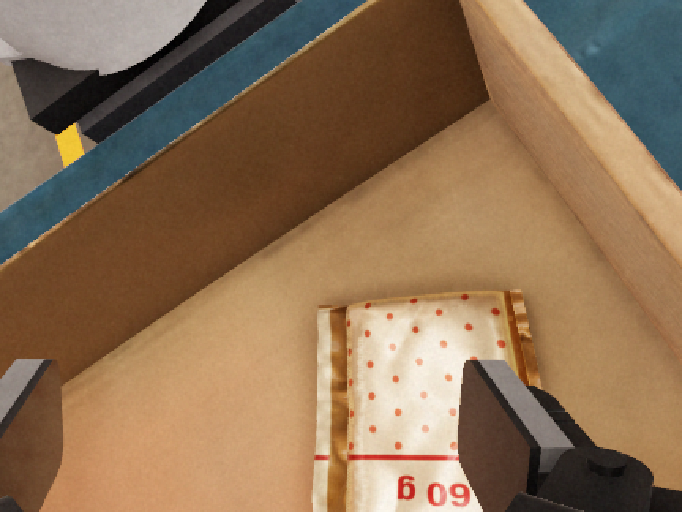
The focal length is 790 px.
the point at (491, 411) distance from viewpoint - 13 cm
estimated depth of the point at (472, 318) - 30 cm
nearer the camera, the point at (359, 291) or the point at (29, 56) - The point at (359, 291)
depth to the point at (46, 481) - 14 cm
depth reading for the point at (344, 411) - 32 cm
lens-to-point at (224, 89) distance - 41 cm
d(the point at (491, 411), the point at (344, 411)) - 19 cm
